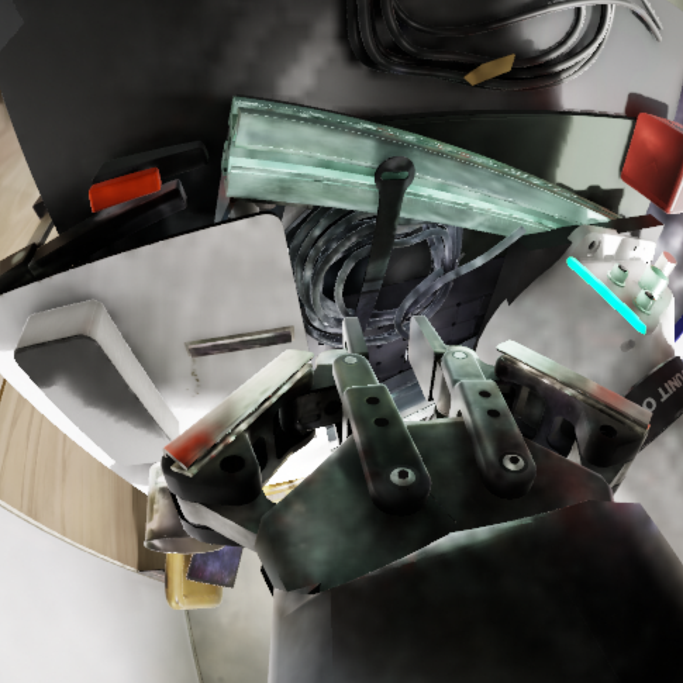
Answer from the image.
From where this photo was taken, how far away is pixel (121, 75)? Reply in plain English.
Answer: From the viewpoint of this photo, pixel (121, 75) is 12.8 centimetres away.
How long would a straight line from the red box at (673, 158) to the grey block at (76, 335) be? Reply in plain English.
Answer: Measured in 3D, the distance from the red box at (673, 158) to the grey block at (76, 335) is 43.3 centimetres.
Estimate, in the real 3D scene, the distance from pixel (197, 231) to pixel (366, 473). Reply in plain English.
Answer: The segment joining pixel (197, 231) and pixel (366, 473) has a length of 12.2 centimetres.
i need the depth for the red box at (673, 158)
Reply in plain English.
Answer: The z-distance from the camera to the red box at (673, 158) is 20.7 centimetres.
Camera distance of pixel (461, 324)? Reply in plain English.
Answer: From the lens, pixel (461, 324) is about 35.0 centimetres away.
